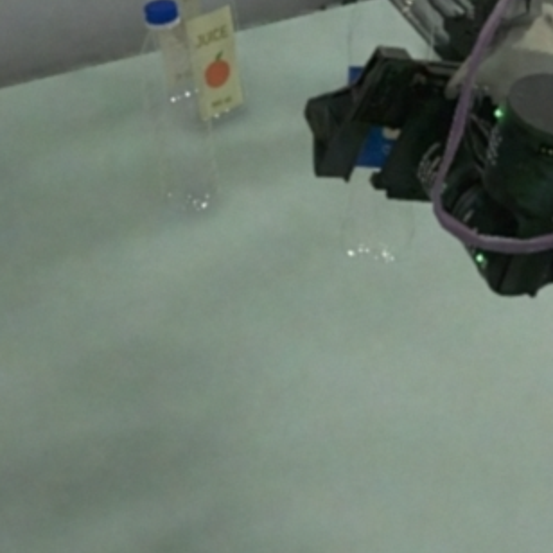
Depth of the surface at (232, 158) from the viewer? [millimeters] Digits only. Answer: 1040
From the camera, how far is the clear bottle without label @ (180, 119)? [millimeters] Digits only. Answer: 901
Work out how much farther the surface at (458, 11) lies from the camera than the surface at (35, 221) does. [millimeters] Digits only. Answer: 223
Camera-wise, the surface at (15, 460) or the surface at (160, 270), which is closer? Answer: surface at (15, 460)
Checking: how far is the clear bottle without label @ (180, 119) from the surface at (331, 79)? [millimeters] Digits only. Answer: 288
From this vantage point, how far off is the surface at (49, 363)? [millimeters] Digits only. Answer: 855
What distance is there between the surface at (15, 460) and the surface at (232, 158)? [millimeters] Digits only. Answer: 402
